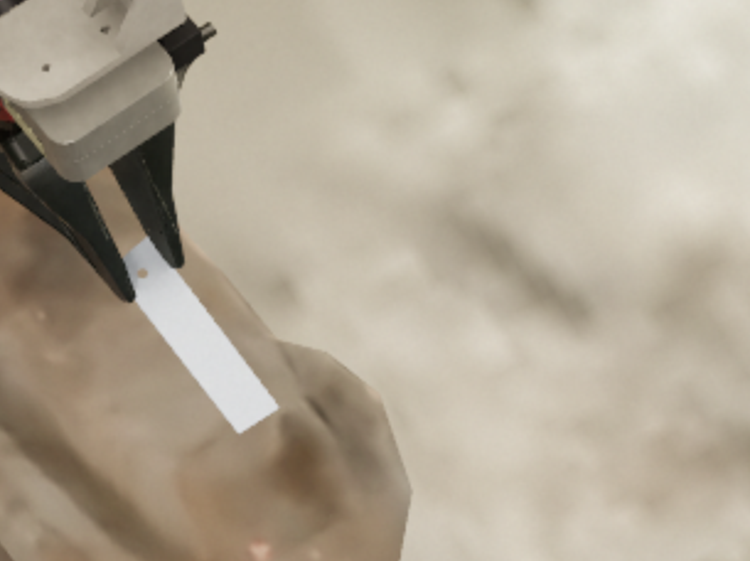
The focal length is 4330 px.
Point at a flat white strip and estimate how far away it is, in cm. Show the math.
Pixel: (156, 301)
Edges: (129, 251), (259, 420)
Size in pixels = √((259 − 129)² + (420 − 251)²) = 213 px
Actual size ≈ 7.0 cm
Distance from the camera = focal length × actual size ÷ size in pixels = 4330 × 7.0 ÷ 213 = 142.3 cm
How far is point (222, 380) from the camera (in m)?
1.360
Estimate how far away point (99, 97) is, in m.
1.210
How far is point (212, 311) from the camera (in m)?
1.423
